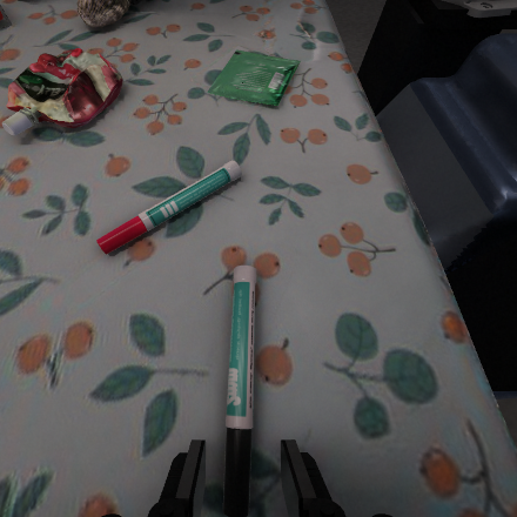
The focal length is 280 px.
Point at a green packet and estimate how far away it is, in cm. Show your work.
Pixel: (261, 69)
Opposite edges: (221, 71), (288, 83)
Size in the image = √((288 − 221)² + (83 − 71)²) = 68 px
Physical size ≈ 8.9 cm
Distance = focal length × physical size / size in the image = 280 × 8.9 / 68 = 36.6 cm
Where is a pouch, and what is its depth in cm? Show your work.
Pixel: (58, 99)
Opposite edges: (31, 123), (100, 54)
Size in the image = √((100 − 31)² + (123 − 54)²) = 98 px
Physical size ≈ 10.9 cm
Distance = focal length × physical size / size in the image = 280 × 10.9 / 98 = 31.1 cm
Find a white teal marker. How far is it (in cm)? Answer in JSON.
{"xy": [240, 405], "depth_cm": 16.6}
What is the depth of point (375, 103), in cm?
57.3
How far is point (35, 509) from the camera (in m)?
0.154
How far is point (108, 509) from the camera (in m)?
0.155
